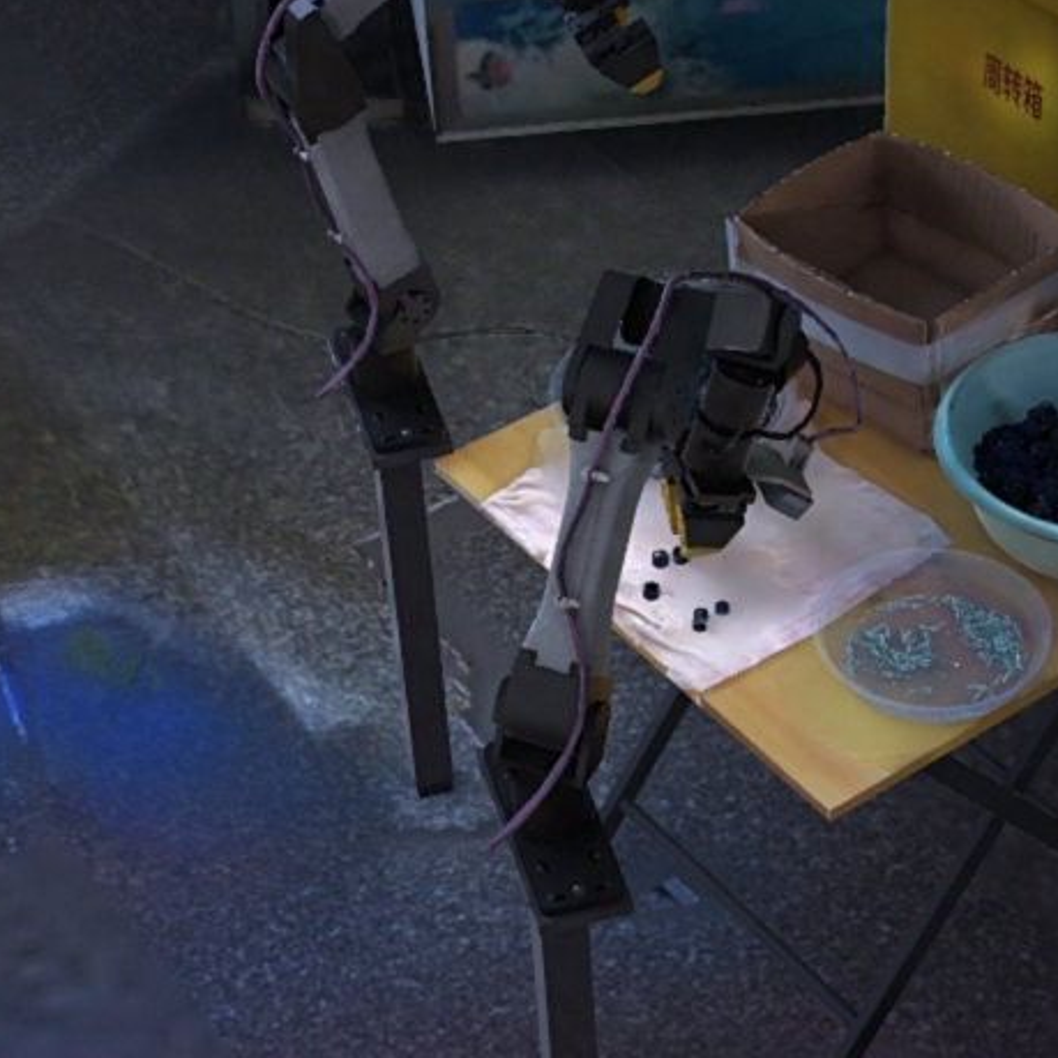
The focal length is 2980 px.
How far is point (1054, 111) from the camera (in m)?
3.08
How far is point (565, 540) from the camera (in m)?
2.36
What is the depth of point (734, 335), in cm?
250.4
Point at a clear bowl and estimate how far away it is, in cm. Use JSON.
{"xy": [1001, 582], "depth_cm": 264.9}
